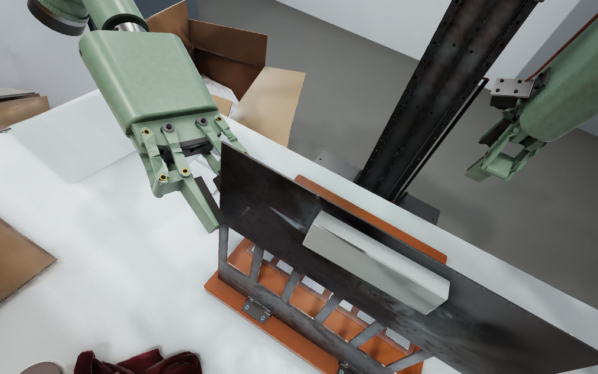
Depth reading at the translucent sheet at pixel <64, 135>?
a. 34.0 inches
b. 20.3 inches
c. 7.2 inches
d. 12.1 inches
b
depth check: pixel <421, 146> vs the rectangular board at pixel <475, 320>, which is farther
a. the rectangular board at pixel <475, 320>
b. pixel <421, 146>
b
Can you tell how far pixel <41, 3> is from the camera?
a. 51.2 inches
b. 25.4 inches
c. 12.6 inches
c
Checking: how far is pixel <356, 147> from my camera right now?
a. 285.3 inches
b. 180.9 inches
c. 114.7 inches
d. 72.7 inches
d
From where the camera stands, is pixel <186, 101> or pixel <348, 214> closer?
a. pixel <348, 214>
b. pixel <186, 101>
a
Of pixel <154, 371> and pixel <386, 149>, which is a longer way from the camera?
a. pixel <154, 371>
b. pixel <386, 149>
b
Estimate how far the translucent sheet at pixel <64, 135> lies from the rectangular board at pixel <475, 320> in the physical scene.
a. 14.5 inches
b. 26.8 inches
b
